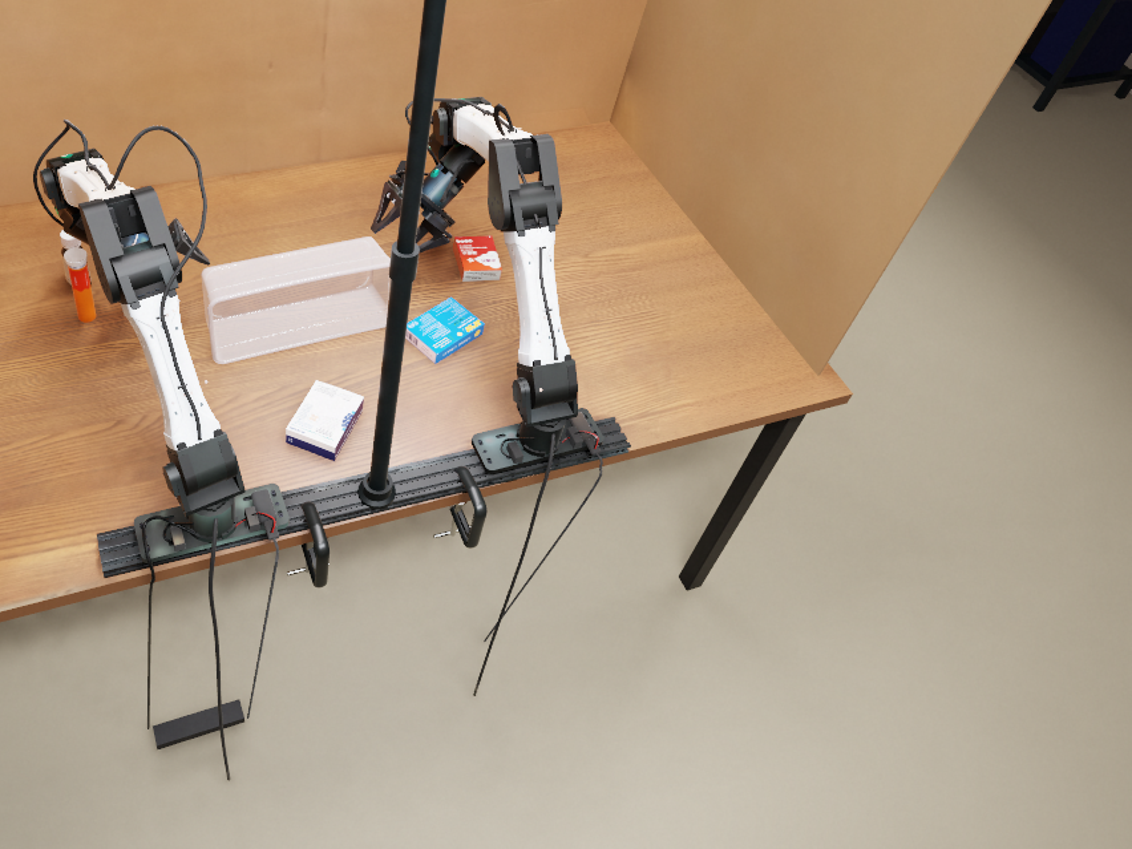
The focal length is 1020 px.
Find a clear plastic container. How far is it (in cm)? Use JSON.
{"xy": [266, 304], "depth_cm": 171.0}
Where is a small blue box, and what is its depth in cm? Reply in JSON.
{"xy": [451, 322], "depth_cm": 171.9}
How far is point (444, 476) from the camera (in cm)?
151.0
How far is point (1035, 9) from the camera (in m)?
1.285
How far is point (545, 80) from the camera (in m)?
2.067
